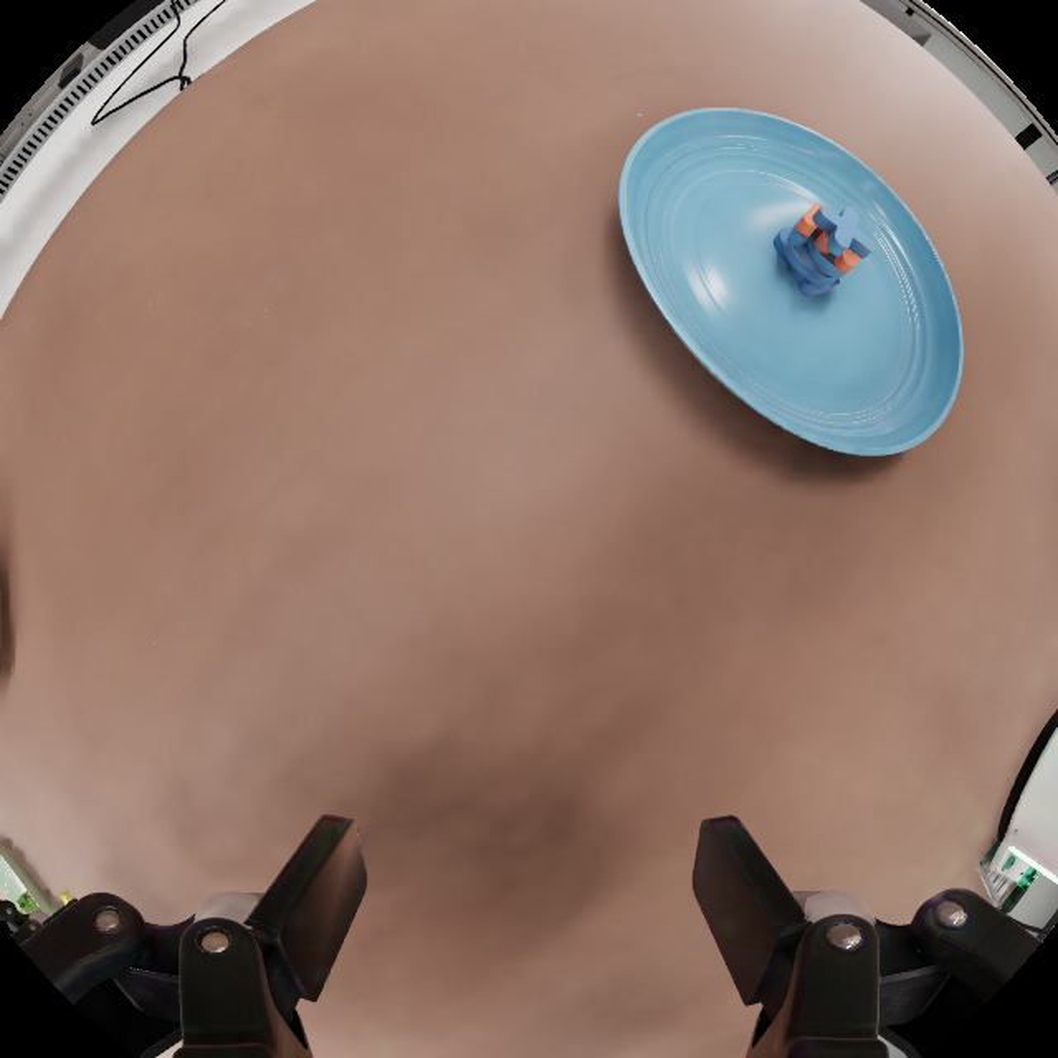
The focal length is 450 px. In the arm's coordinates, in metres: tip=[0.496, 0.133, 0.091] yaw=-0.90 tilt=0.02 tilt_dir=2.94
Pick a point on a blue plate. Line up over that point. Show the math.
Blue plate: pixel (690, 197)
Spot straight below the gripper: (534, 704)
Offset right in the image ≈ 0.077 m
Offset up in the image ≈ 0.236 m
Image right, in the arm's axes = (cos(yaw), sin(yaw)) = (cos(-0.90), sin(-0.90)) = (0.622, -0.783)
Image up, in the arm's axes = (-sin(yaw), cos(yaw)) = (0.783, 0.622)
Move = offset right × image right + offset up × image up = 0.077 × (0.622, -0.783) + 0.236 × (0.783, 0.622) = (0.233, 0.087) m
Goal = tip + move = (0.496, 0.133) + (0.233, 0.087) = (0.729, 0.220) m
Length of the move = √(0.233² + 0.087²) = 0.249 m
Lined up already (within 0.02 m)? 0.249 ≥ 0.02, so no
